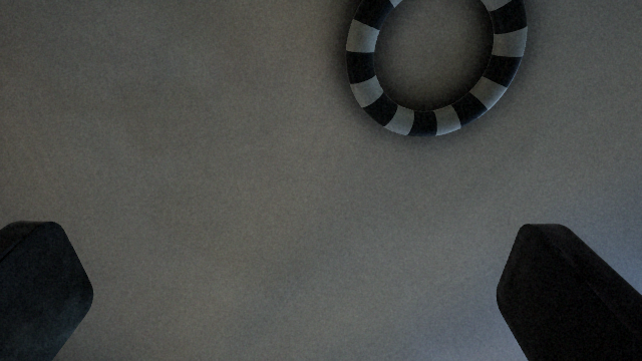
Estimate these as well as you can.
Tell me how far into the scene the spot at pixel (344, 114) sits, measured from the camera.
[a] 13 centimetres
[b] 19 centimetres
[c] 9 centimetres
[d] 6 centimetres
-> a
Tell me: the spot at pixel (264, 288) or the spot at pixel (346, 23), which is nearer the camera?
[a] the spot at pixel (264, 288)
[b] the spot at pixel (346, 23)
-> b
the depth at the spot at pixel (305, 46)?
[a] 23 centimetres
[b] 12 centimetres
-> b
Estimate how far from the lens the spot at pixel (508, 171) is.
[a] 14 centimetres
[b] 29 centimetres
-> a
